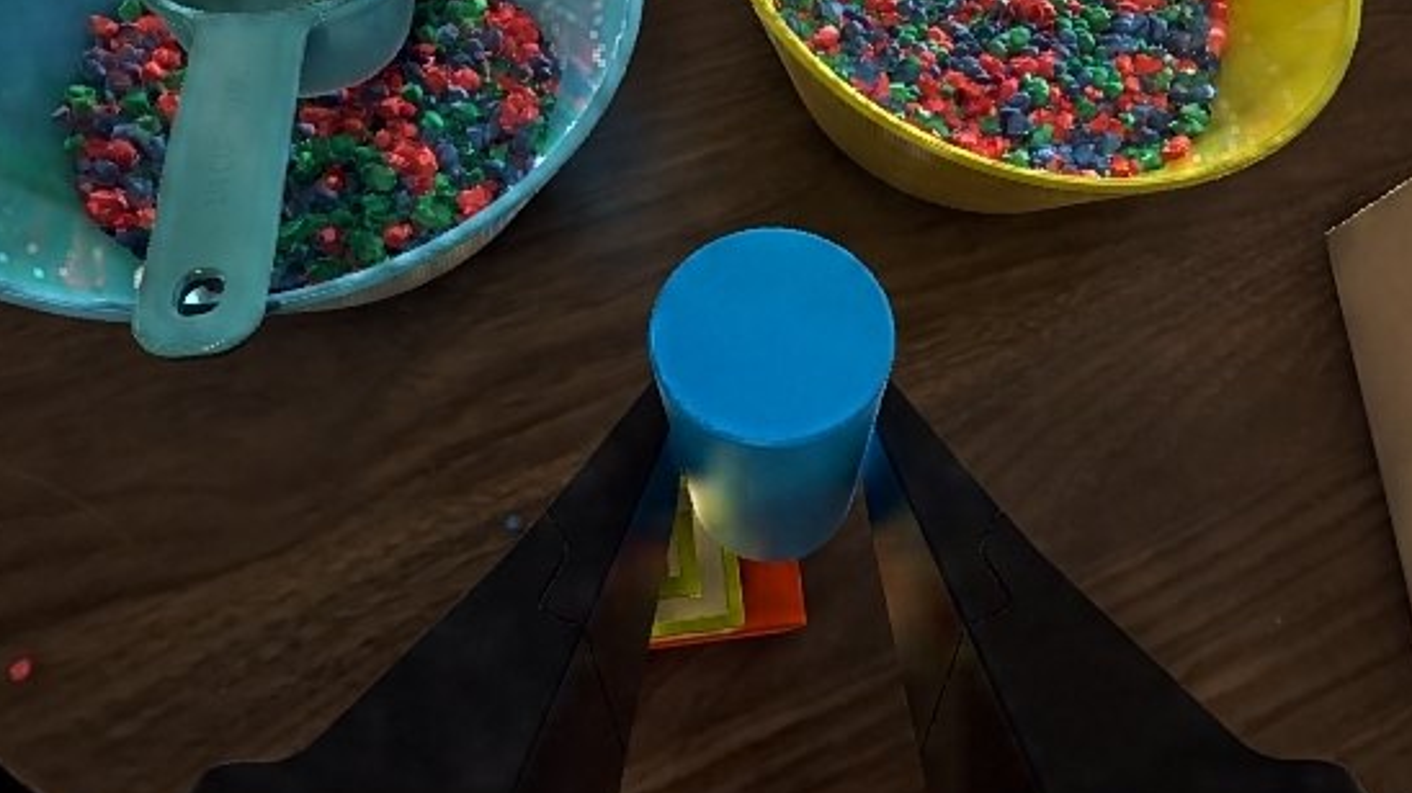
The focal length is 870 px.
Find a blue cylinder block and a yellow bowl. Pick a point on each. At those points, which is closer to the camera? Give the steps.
Blue cylinder block: at (797, 410), depth ≈ 9.7 cm
Yellow bowl: at (1274, 34), depth ≈ 24.5 cm
Comparison: 9.7 < 24.5
Closer to the camera: blue cylinder block
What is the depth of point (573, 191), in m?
0.255
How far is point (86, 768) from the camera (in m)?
0.188
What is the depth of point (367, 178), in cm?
22.1
